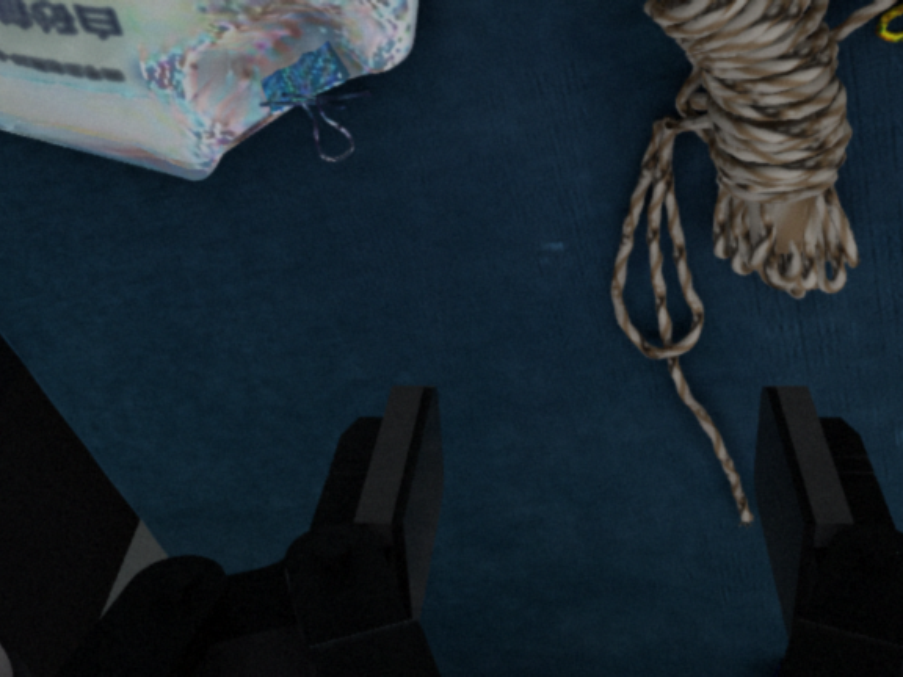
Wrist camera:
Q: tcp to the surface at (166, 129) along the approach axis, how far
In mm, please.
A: 202 millimeters
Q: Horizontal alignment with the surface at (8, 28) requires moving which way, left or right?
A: left
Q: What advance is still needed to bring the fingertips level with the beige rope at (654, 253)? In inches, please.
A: 9.3 inches
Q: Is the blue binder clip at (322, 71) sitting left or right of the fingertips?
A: left
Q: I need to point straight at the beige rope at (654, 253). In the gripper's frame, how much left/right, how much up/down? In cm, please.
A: right by 2.4 centimeters / down by 8.0 centimeters
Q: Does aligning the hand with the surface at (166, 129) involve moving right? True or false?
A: false
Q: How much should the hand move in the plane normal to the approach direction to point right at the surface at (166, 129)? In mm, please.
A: left by 135 millimeters / down by 20 millimeters
